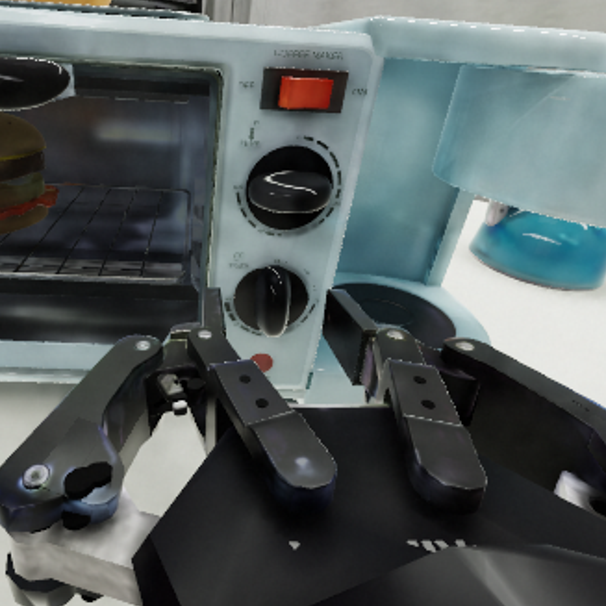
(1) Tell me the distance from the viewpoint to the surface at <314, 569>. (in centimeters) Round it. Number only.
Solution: 7
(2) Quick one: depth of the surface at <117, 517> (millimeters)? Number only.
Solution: 73
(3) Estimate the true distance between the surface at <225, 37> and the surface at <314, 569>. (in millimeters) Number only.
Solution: 151
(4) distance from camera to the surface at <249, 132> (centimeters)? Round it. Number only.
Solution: 15
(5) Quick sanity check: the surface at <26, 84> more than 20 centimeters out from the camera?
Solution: no
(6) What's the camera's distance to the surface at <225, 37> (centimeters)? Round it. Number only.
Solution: 13
